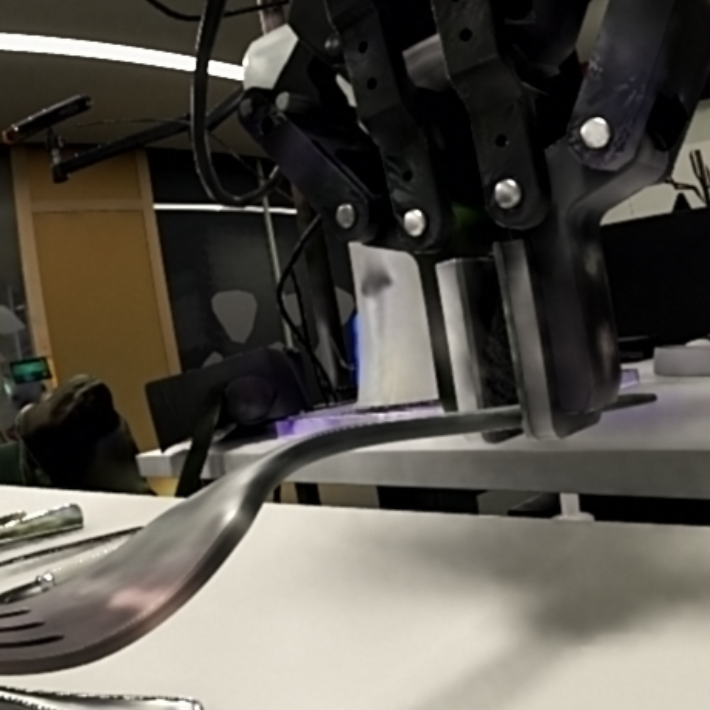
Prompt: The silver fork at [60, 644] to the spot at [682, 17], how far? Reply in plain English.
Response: It's about 12.1 cm.

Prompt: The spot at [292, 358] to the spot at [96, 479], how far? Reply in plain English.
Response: It's about 134.3 cm.

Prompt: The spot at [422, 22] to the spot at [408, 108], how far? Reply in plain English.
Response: It's about 2.0 cm.

